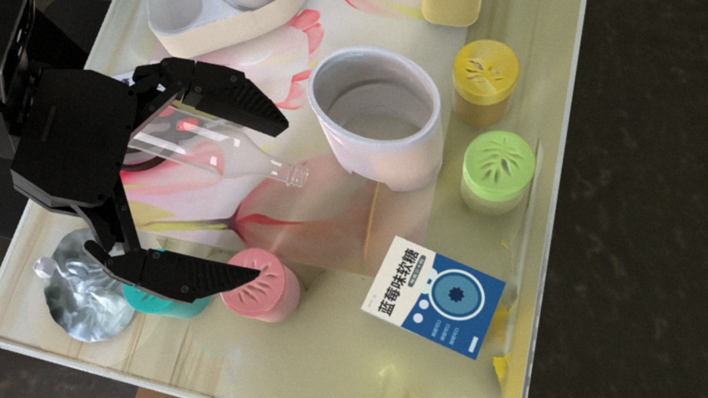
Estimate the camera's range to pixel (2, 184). 1119 mm
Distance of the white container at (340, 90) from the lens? 554 mm
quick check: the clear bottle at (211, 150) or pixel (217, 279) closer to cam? Pixel (217, 279)
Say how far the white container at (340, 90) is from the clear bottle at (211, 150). 150 mm
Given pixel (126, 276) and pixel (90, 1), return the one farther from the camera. Pixel (90, 1)
